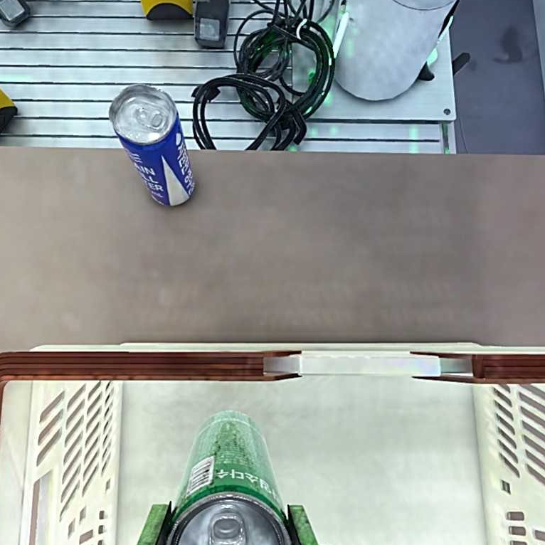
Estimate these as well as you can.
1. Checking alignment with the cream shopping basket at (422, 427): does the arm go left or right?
right
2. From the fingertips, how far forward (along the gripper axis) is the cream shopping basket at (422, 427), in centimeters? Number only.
20.2
